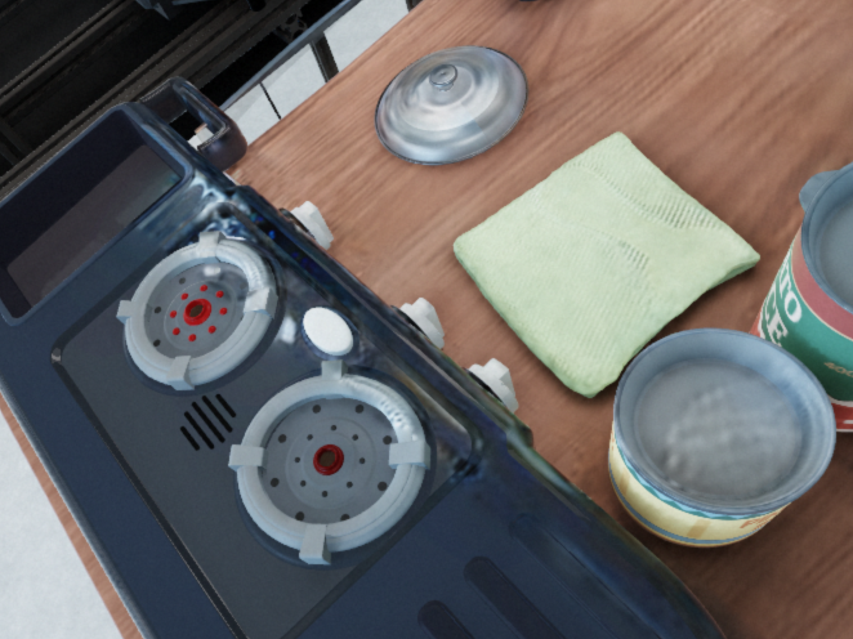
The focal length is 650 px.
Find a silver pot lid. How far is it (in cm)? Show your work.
Location: (482, 97)
Endpoints: (380, 141), (523, 69)
Size in pixels = sqrt((523 - 380)**2 + (141 - 69)**2) = 160 px
Actual size ~ 9.2 cm
Depth = focal length * actual size / size in pixels = 650 * 9.2 / 160 = 37.4 cm
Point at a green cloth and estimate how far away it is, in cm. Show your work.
Location: (593, 304)
Endpoints: (512, 328), (681, 189)
Size in pixels = sqrt((681 - 512)**2 + (328 - 189)**2) = 219 px
Actual size ~ 10.6 cm
Depth = focal length * actual size / size in pixels = 650 * 10.6 / 219 = 31.5 cm
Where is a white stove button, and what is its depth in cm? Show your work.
Location: (335, 329)
Endpoints: (314, 345), (341, 318)
Size in pixels = sqrt((341 - 314)**2 + (345 - 318)**2) = 38 px
Actual size ~ 1.7 cm
Depth = focal length * actual size / size in pixels = 650 * 1.7 / 38 = 29.1 cm
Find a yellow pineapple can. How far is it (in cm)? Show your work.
Location: (746, 400)
Endpoints: (722, 328), (722, 545)
Size in pixels = 545 - 328 = 217 px
Actual size ~ 8.1 cm
Depth = focal length * actual size / size in pixels = 650 * 8.1 / 217 = 24.3 cm
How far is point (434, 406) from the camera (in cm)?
27.1
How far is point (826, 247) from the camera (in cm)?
21.6
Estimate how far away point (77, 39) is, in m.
0.55
